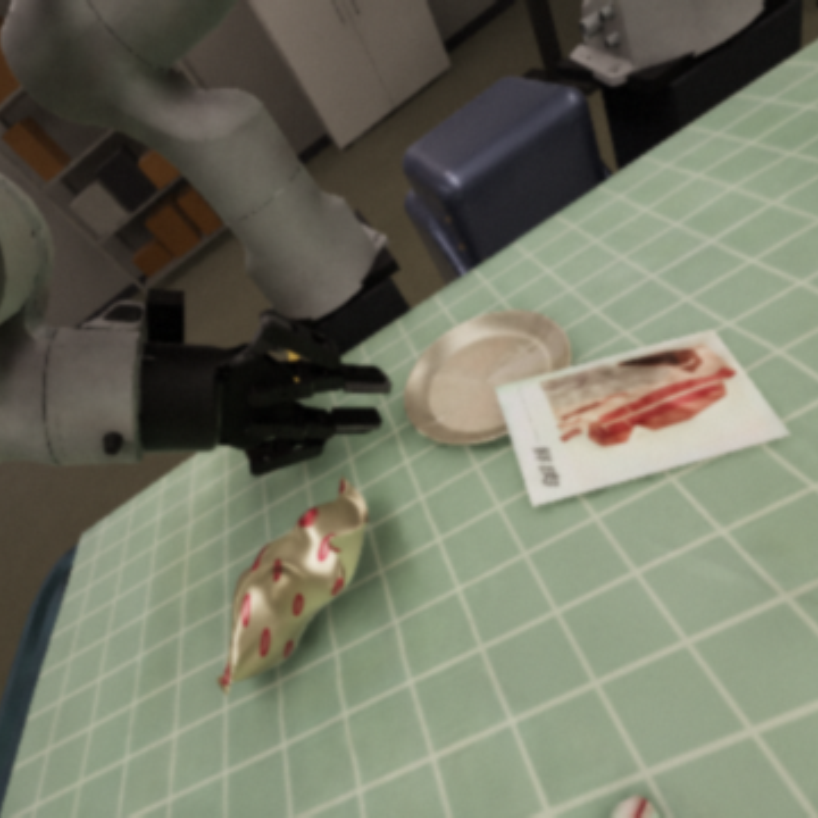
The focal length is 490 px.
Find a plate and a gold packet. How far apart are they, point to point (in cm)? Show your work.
Plate: at (444, 403), depth ≈ 41.3 cm
Gold packet: at (264, 610), depth ≈ 31.2 cm
Offset across the image ≈ 18.6 cm
Depth offset = 41.3 − 31.2 = 10.1 cm
Straight-line distance = √(offset across the image² + depth offset²) = √(18.6² + 10.1²) = 21.2 cm
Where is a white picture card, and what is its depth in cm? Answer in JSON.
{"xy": [682, 398], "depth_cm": 30.2}
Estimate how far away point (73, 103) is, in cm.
46.1
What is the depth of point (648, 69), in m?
0.546
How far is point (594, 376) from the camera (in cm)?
33.8
